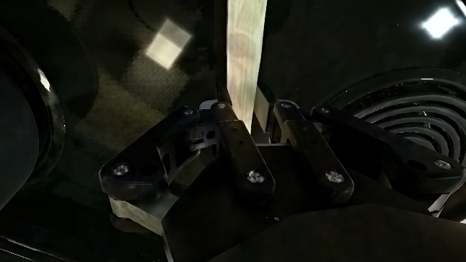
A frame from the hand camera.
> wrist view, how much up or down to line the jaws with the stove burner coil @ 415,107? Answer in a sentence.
The up/down move of the end effector in its own frame that lines it up with the stove burner coil @ 415,107 is 0.031 metres down.
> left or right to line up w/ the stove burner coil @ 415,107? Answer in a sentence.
The lateral correction needed for the stove burner coil @ 415,107 is to the right.
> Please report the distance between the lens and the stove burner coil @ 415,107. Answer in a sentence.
The z-distance from the camera to the stove burner coil @ 415,107 is 0.217 metres.
